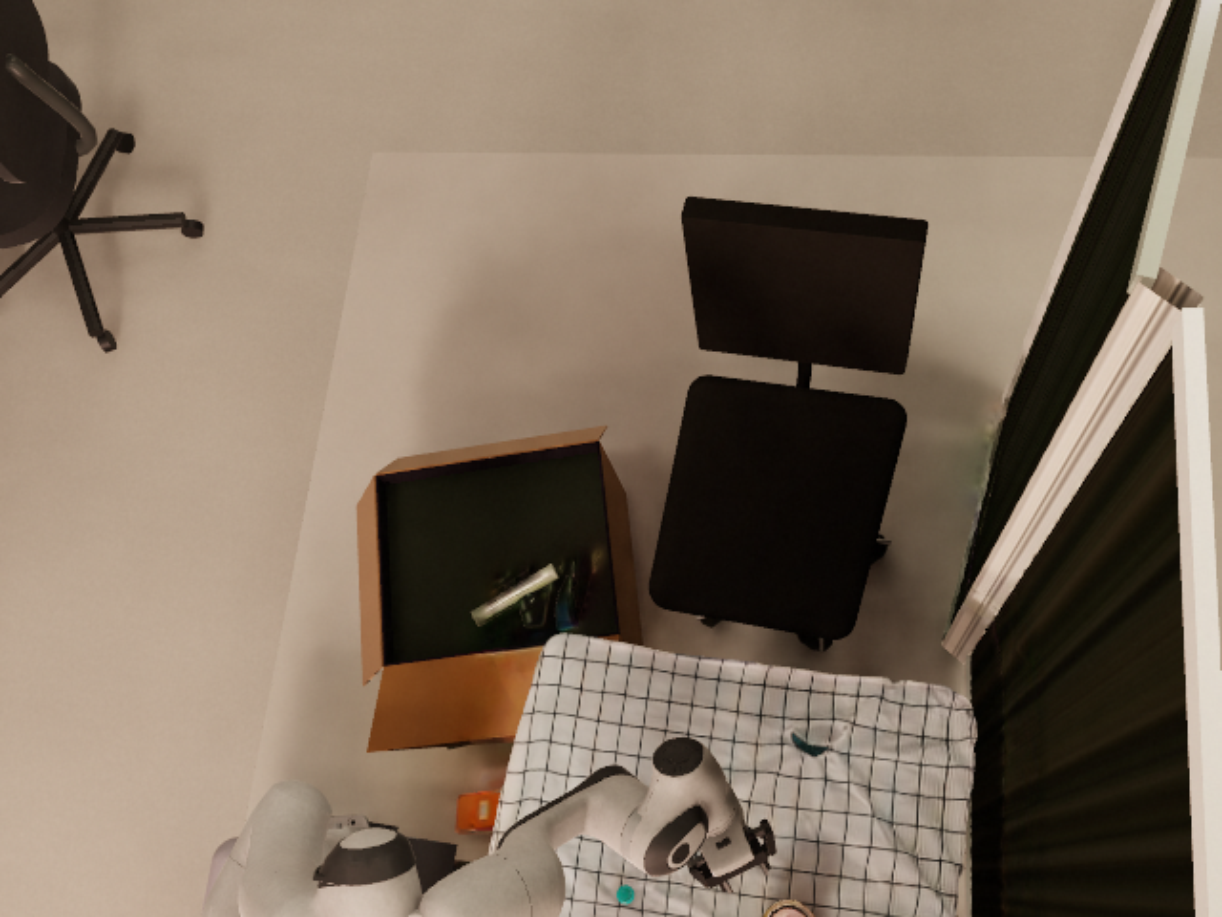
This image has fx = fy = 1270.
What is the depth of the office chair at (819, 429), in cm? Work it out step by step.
Actual size ≈ 42.2 cm
Opposite edges: (681, 416), (903, 438)
Apparent size = sqrt((903 - 681)^2 + (438 - 416)^2) = 223 px
Depth = focal length * actual size / apparent size = 1270 * 42.2 / 223 = 240.3 cm
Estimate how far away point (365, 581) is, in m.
2.677
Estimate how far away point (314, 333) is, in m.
3.188
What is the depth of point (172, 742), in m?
2.901
